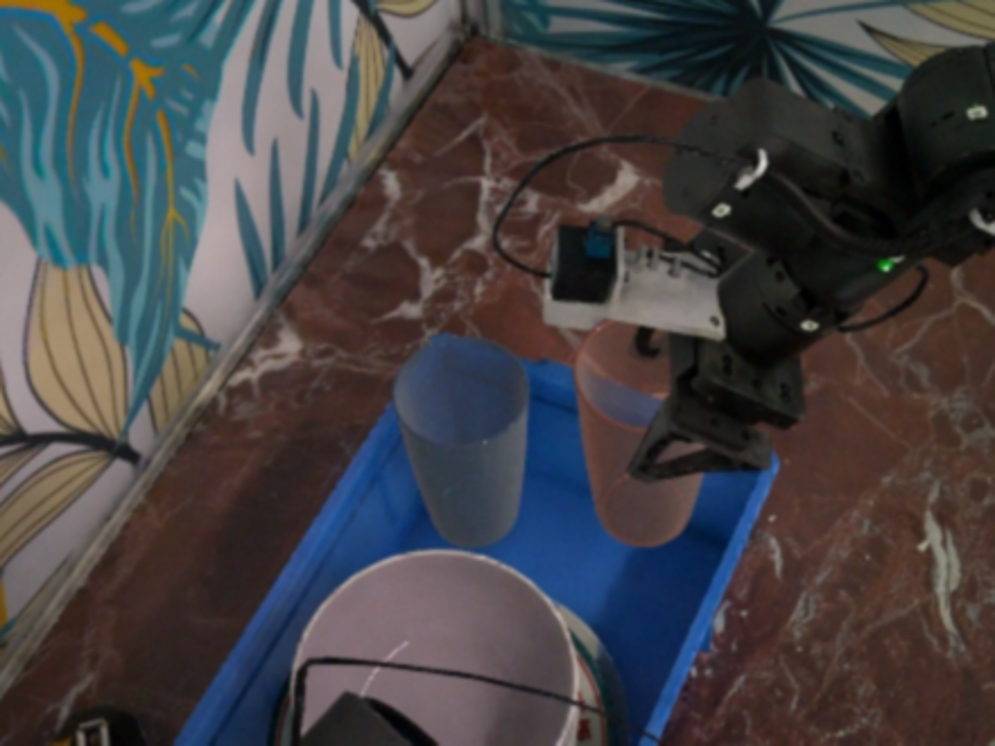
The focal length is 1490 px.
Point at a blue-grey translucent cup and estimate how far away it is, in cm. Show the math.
Location: (480, 480)
Edges: (405, 441), (526, 441)
Size in the image = 526 - 405 = 121 px
Actual size ~ 7.5 cm
Distance = focal length * actual size / size in the image = 1490 * 7.5 / 121 = 92.4 cm
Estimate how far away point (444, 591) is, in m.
0.864
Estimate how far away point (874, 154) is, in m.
0.680
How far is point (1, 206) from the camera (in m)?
0.853
